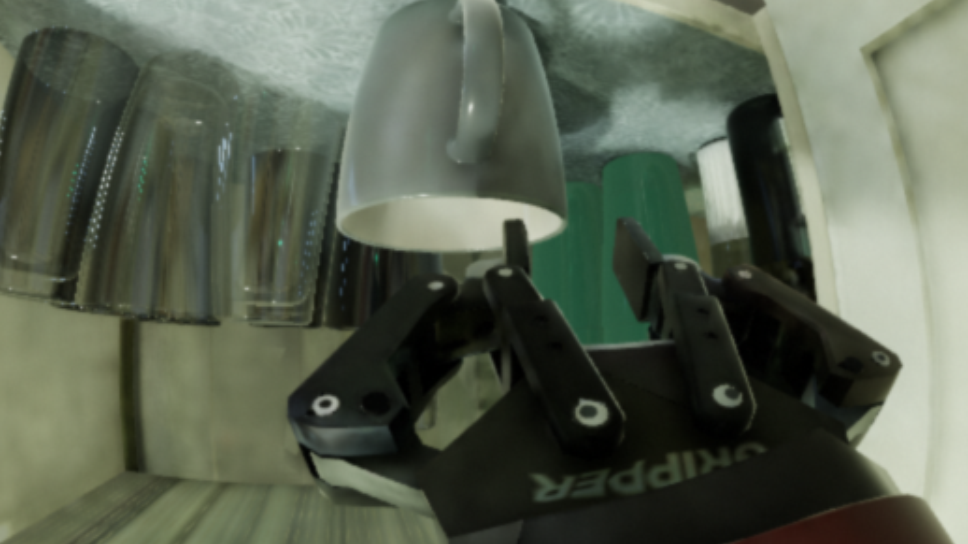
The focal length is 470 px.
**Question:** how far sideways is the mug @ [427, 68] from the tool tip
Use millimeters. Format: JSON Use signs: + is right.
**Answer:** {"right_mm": -52}

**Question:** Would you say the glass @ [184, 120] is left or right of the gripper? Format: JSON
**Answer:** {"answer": "left"}

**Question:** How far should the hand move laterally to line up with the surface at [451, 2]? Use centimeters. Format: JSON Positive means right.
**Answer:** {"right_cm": -4.4}

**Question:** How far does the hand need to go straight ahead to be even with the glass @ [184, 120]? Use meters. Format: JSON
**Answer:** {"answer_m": 0.043}

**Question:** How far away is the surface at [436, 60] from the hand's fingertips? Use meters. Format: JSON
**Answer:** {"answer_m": 0.084}

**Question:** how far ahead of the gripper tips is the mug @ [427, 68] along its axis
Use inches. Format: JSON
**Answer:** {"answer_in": 0.9}

